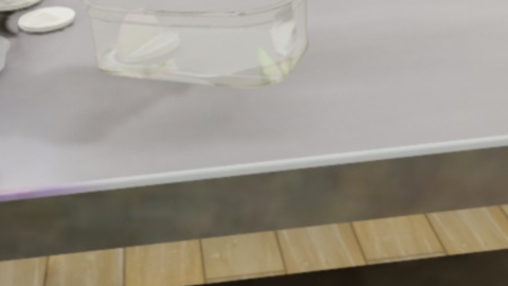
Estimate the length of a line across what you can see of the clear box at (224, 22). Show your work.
Actual size ≈ 13.3 cm
Edges: (89, 18), (306, 26)
Apparent size = √((306 - 89)² + (26 - 18)²) = 217 px
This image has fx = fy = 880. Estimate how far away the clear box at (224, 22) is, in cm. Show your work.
Distance from the camera = focal length · actual size / apparent size = 880 · 13.3 / 217 = 53.9 cm
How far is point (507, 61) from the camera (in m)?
0.517
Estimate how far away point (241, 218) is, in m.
0.447
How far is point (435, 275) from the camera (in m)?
1.256
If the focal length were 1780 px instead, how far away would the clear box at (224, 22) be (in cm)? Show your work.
Distance from the camera = focal length · actual size / apparent size = 1780 · 13.3 / 217 = 109.1 cm
